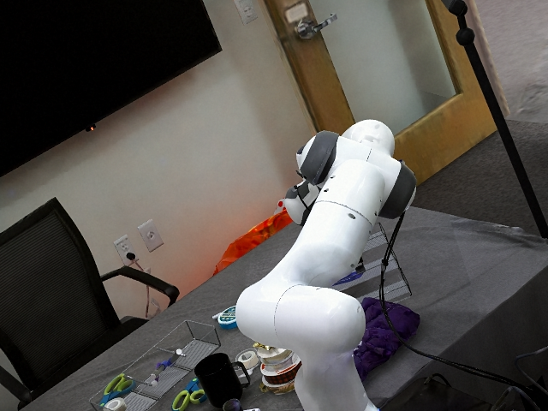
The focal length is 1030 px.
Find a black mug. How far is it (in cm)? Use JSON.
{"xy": [219, 388], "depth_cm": 226.4}
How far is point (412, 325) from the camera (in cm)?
227.6
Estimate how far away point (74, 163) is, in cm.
392.0
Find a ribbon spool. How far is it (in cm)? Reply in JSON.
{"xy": [290, 385], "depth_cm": 226.6}
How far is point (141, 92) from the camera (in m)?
3.90
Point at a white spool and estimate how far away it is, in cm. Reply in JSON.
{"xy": [275, 367], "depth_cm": 227.1}
